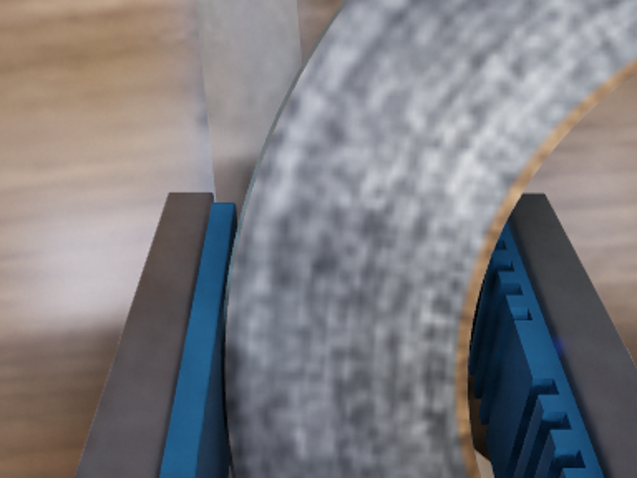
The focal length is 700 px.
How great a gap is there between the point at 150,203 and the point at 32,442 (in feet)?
0.168

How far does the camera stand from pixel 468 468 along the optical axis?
7.7 cm

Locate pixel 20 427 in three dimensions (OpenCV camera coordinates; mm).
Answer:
(-57, 36, 133)

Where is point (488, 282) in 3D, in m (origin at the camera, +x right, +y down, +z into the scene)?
(0.021, 0.005, 0.085)

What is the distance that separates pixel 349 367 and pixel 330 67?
0.104 feet

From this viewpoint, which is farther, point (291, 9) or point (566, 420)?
point (291, 9)

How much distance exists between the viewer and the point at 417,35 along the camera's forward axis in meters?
0.072

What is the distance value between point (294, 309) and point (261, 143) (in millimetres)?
59

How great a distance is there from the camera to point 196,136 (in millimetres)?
128

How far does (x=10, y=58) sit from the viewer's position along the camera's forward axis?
12.5 centimetres

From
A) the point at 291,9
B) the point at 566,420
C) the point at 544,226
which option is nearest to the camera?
the point at 566,420

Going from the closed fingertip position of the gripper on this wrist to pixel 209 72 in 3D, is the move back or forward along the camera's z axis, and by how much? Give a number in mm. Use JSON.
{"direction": "forward", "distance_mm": 29}

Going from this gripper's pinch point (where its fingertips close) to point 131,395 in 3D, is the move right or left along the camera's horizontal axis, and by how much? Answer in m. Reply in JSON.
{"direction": "left", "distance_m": 0.022}

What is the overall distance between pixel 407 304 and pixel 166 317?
25 millimetres

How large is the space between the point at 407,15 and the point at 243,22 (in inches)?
2.39

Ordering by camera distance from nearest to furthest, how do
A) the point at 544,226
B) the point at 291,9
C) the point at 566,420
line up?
the point at 566,420 → the point at 544,226 → the point at 291,9

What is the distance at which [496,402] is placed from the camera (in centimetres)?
8.1

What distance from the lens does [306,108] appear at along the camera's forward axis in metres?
0.072

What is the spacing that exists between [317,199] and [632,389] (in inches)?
1.39

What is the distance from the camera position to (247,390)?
0.247ft

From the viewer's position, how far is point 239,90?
127 mm

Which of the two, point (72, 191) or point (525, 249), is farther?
point (72, 191)

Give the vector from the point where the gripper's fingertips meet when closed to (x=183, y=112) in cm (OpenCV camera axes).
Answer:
(-2.9, -2.7, 3.0)

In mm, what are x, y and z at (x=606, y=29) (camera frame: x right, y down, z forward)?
(29, -21, 72)

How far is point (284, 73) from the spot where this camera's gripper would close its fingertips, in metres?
0.046

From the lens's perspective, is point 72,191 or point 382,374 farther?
point 72,191

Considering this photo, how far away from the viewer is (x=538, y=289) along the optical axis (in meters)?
0.077
